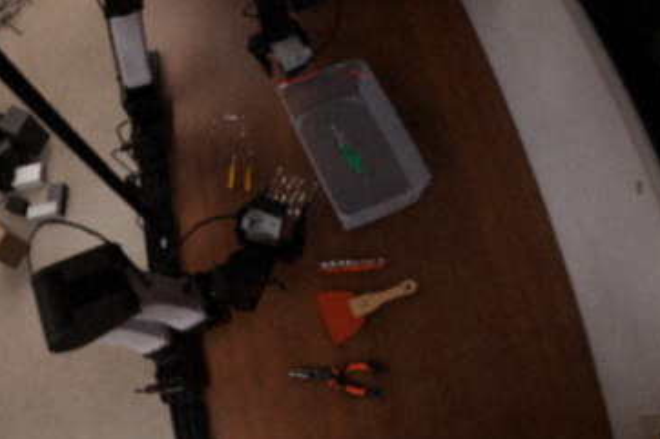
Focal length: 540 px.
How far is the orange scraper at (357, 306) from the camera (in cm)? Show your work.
True size ≈ 18.2 cm
Endpoints: (324, 320), (417, 283)
Size in the image = √((417 − 324)² + (320 − 283)²) = 100 px
Distance = focal length × true size ÷ size in the image = 540 × 18.2 ÷ 100 = 98.3 cm
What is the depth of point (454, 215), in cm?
104.9
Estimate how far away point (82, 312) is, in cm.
55.7
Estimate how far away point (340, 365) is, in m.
0.961
